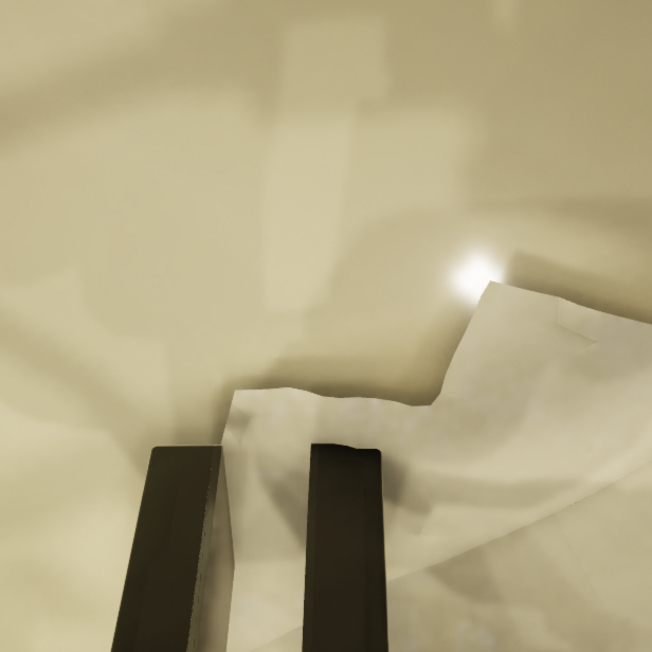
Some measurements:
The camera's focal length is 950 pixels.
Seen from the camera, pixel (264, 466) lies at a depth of 4.4 inches.
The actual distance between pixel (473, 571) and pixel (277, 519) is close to 1.0 inches.
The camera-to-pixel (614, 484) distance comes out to 4.2 inches.
